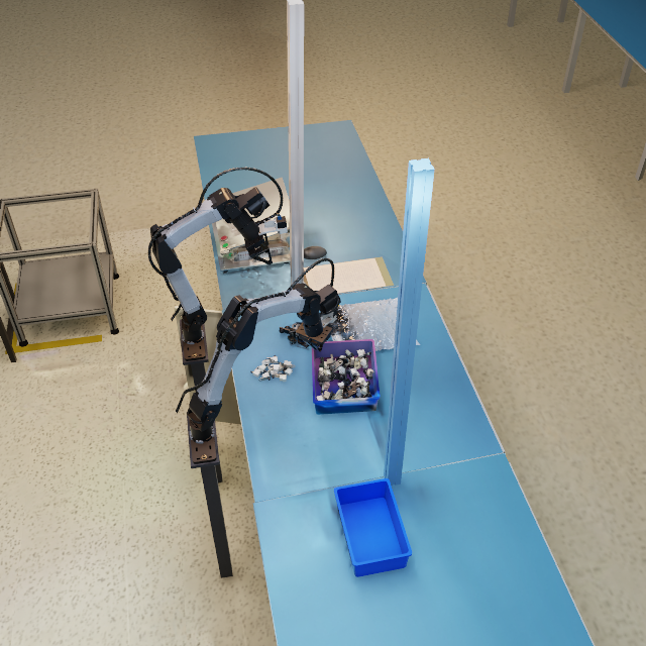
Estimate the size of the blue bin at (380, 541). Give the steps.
Actual size ≈ 24.4 cm
Opposite edges: (362, 482), (385, 571)
Size in the image = √((385 − 362)² + (571 − 482)²) = 92 px
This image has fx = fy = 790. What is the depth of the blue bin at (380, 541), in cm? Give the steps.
Depth = focal length × actual size / size in the image = 790 × 24.4 / 92 = 209.5 cm
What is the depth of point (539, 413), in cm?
348.8
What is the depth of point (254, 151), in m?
3.549
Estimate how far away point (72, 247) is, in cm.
347.6
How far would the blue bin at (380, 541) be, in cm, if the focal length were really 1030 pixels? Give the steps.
Depth = focal length × actual size / size in the image = 1030 × 24.4 / 92 = 273.2 cm
